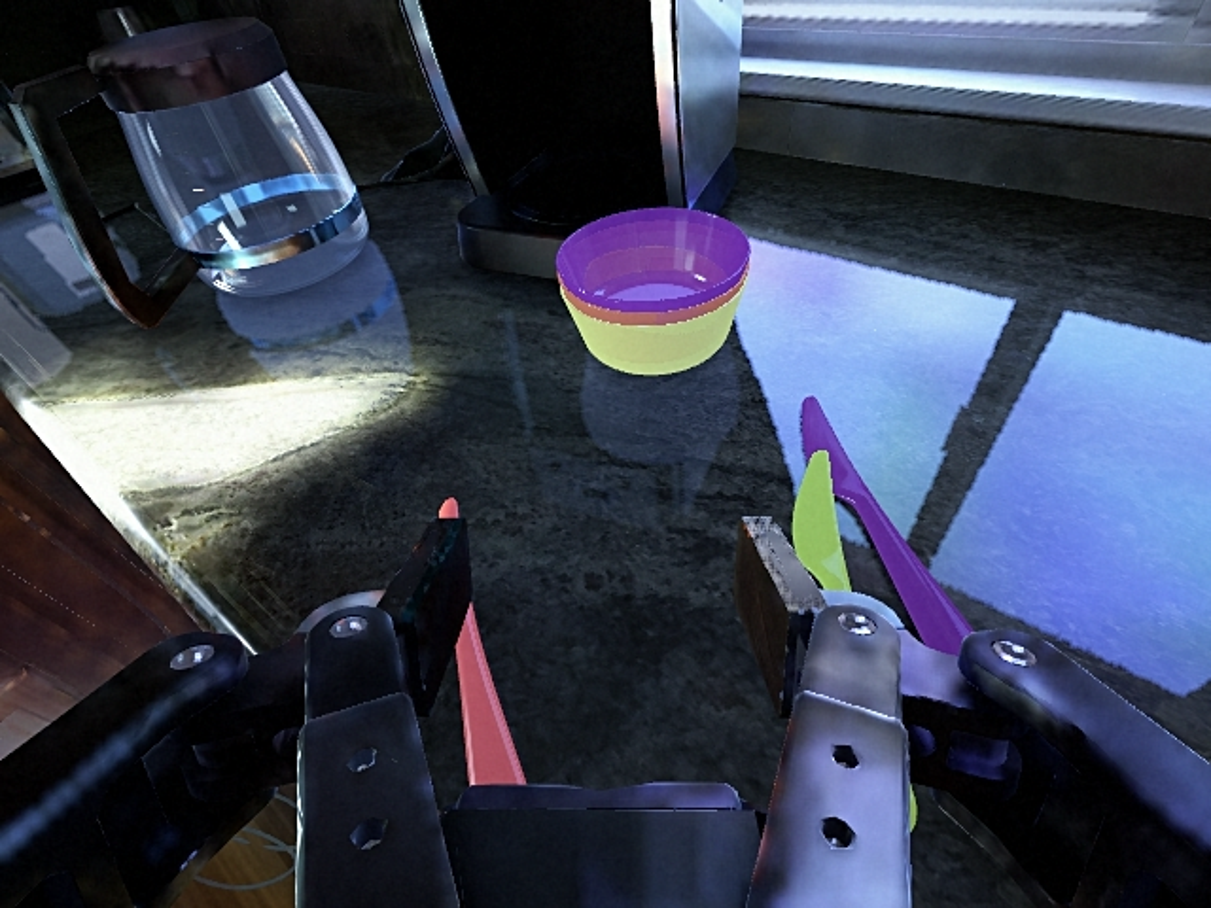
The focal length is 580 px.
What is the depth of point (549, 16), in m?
0.503
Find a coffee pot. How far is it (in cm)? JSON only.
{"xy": [190, 46], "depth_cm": 39.2}
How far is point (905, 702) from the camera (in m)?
0.081
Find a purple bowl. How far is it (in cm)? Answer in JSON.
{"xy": [619, 258], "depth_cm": 41.3}
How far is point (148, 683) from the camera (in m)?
0.074
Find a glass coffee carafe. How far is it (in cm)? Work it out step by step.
Position in the image: (218, 140)
Edges: (66, 229), (315, 116)
Apparent span = √((315 − 66)² + (229 − 116)²) = 273 px
Real span ≈ 19.5 cm
Depth = focal length × real span / apparent span = 580 × 19.5 / 273 = 41.4 cm
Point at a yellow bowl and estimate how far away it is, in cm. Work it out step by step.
Position in the image: (651, 345)
Edges: (580, 332), (731, 321)
Apparent span = √((731 − 580)² + (332 − 321)²) = 151 px
Real span ≈ 9.4 cm
Depth = focal length × real span / apparent span = 580 × 9.4 / 151 = 36.1 cm
